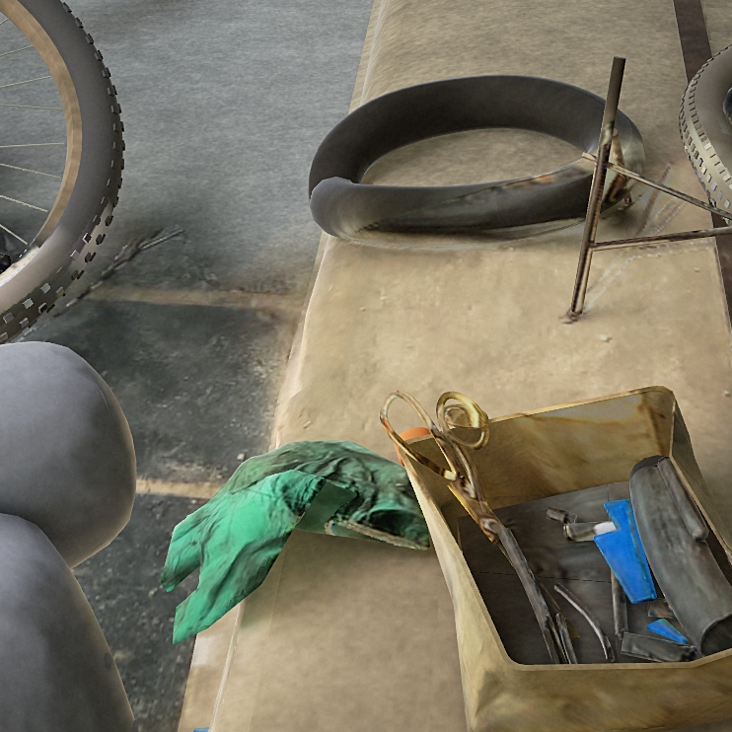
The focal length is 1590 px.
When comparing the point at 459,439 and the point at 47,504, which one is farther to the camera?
the point at 459,439

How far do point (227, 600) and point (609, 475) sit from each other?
1.140ft

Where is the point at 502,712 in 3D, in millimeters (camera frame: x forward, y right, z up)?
(1080, 93, -236)

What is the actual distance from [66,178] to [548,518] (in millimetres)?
826

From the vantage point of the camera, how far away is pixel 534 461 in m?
1.30

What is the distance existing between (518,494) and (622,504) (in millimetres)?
103

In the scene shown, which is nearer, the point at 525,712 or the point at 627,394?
the point at 525,712

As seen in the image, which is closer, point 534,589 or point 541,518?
point 534,589

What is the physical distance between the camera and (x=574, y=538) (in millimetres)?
1242

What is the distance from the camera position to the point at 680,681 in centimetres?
107.4

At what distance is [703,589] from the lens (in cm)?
112.2

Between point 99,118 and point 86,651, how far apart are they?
1.37 metres

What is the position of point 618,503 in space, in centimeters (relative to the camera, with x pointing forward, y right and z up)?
(126.4, 20.1, -11.0)

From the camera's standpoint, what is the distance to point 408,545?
1.26 meters

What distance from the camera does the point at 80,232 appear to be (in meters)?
1.79

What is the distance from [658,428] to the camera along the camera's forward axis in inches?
51.70

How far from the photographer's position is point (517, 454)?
128.6cm
